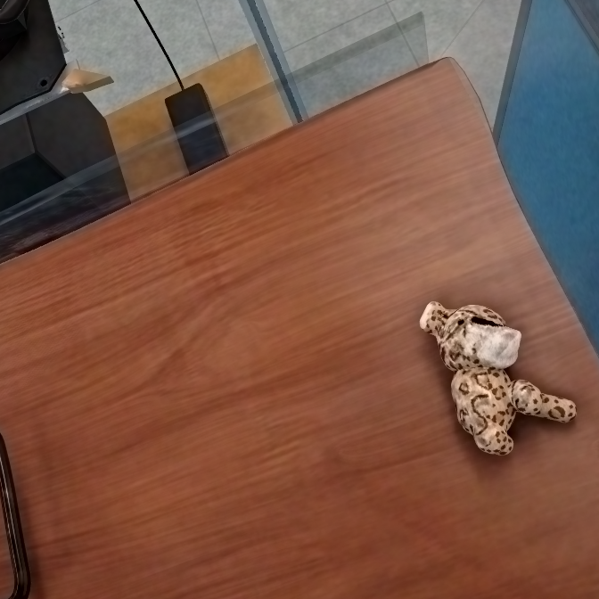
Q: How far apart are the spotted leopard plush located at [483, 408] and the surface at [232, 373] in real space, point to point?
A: 13.6 cm
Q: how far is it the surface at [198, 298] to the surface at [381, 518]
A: 15.9 cm
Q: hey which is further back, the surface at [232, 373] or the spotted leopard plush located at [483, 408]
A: the surface at [232, 373]
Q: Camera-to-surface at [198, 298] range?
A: 44.0 cm
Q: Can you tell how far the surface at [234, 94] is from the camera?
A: 114.8 cm
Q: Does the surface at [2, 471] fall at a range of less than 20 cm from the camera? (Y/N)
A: N
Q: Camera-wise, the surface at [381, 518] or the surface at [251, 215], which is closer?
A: the surface at [381, 518]
